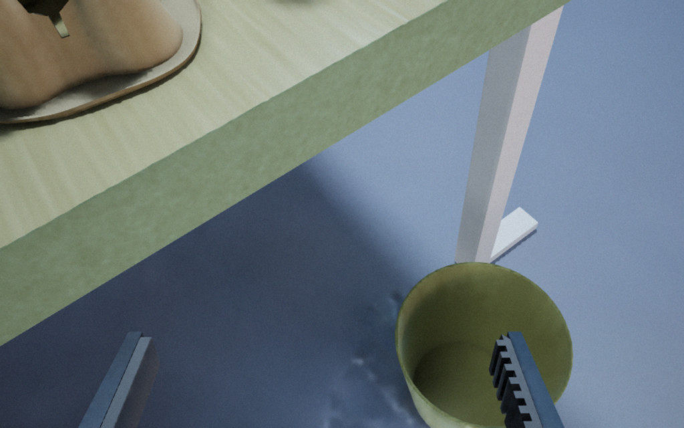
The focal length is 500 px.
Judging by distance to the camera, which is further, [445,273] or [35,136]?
[445,273]

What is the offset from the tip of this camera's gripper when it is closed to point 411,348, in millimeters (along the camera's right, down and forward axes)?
(112, 172, 645)

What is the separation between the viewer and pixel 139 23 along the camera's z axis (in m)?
0.205

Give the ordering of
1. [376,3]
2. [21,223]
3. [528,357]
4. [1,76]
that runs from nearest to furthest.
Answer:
[528,357] < [21,223] < [1,76] < [376,3]

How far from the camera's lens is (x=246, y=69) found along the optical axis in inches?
8.34

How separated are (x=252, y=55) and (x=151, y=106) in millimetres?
48

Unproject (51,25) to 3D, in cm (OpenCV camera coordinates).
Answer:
(-11.5, -7.5, 20.0)

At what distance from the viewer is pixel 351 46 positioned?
0.213 meters

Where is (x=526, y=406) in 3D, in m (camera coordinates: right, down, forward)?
(0.043, 0.045, 0.116)

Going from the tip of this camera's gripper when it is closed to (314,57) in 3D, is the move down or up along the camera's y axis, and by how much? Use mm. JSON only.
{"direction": "up", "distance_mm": 103}

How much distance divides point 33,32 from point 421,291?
583 mm

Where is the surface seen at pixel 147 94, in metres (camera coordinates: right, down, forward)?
(-0.081, -0.050, 0.210)

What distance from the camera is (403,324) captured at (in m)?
0.690

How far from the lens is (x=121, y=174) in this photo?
0.186 metres

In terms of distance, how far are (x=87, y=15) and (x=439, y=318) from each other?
2.305ft

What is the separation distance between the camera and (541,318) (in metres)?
0.682

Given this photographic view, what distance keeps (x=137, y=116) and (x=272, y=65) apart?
0.059 meters

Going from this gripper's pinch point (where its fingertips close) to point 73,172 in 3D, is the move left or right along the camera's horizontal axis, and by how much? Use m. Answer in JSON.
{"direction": "left", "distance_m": 0.097}

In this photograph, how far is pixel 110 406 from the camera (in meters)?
0.116

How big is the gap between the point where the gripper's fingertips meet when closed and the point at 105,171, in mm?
111

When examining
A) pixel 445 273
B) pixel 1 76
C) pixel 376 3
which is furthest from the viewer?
pixel 445 273

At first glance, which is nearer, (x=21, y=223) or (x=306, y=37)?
(x=21, y=223)

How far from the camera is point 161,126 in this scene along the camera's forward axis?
198mm

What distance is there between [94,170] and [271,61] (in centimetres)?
8.3

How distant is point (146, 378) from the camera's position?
131mm
